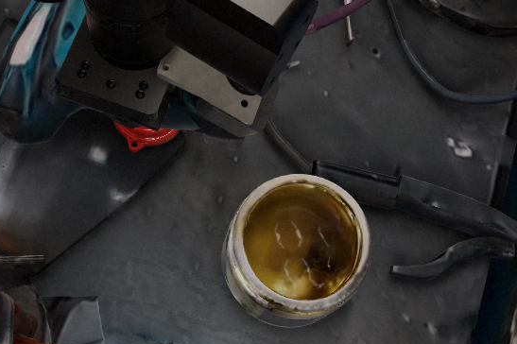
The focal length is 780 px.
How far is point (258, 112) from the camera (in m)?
0.50
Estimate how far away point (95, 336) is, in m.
0.59
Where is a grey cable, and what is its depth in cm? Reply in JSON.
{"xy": [419, 71], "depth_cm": 69.1}
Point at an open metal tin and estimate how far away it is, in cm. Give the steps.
Position in the image: (292, 222)
Edges: (240, 306), (351, 195)
Apparent size = sqrt((351 - 240)**2 + (306 - 195)**2) = 157 px
Actual size ~ 11.9 cm
Distance = focal length * actual size / apparent size = 780 * 11.9 / 157 = 59.1 cm
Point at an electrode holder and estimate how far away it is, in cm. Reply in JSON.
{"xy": [368, 193], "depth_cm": 63.6}
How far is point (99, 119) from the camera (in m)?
0.65
